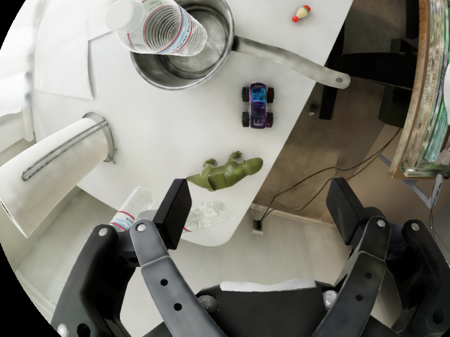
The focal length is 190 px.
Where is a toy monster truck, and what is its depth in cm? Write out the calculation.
Position in the image: (258, 105)
Opposite edges: (258, 82), (258, 129)
Size in pixels = 129 - 82 = 47 px
True size: about 7.3 cm
Distance = focal length * true size / size in pixels = 190 * 7.3 / 47 = 29.5 cm
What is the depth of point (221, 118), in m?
0.329
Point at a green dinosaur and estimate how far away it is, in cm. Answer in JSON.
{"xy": [221, 180], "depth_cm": 32.2}
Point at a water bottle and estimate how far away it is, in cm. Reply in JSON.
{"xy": [169, 20], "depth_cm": 11.9}
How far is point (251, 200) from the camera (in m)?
0.411
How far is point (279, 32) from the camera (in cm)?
26.4
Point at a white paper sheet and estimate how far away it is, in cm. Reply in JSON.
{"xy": [70, 69], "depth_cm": 25.9}
